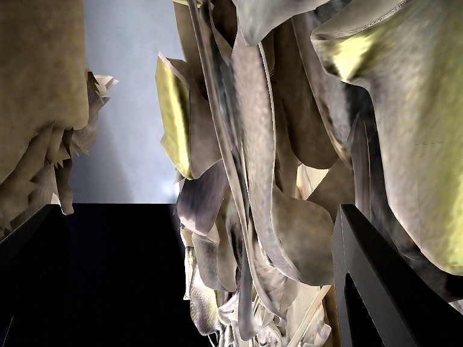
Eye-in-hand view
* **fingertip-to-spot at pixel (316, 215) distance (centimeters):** 13.1
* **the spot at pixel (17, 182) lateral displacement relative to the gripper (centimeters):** 14.3 to the left
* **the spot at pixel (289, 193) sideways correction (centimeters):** 4.3 to the right
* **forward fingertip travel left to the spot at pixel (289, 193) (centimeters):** 14.4
